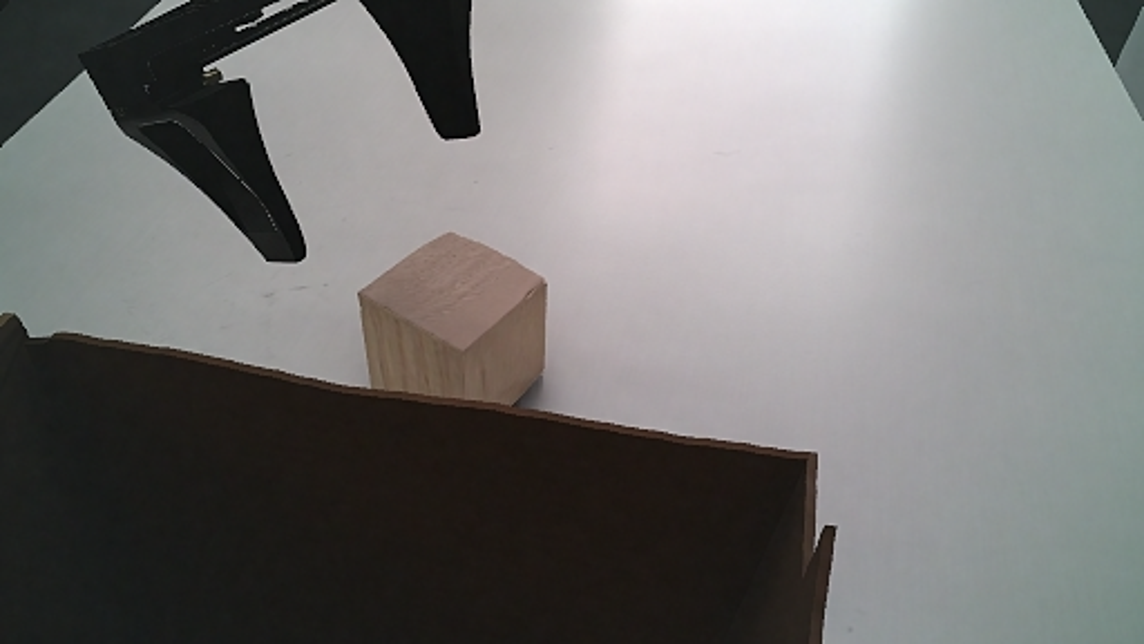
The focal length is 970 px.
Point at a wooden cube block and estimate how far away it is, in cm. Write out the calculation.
Location: (494, 302)
Edge pixels: (359, 303), (545, 326)
Size in pixels = sqrt((545 - 359)^2 + (326 - 303)^2) = 187 px
Physical size ≈ 8.1 cm
Depth = focal length * physical size / size in pixels = 970 * 8.1 / 187 = 42.0 cm
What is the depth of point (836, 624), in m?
0.371
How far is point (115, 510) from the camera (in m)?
0.192
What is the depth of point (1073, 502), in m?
0.419
